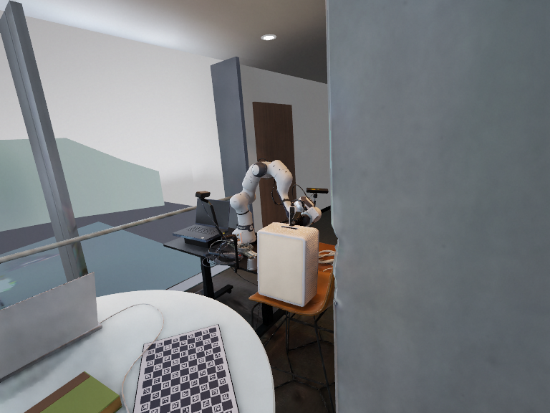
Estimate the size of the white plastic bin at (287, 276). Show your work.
Physical size ≈ 40.2 cm
Opposite edges: (287, 223), (287, 302)
Apparent size = 302 − 223 = 79 px
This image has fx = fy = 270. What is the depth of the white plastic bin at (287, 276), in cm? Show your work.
Distance = focal length × physical size / apparent size = 270 × 40.2 / 79 = 137.4 cm
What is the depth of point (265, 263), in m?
1.425
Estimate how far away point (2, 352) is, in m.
0.616
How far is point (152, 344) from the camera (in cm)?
73.6
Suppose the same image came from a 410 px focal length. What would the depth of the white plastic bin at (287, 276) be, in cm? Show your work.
Distance = focal length × physical size / apparent size = 410 × 40.2 / 79 = 208.6 cm
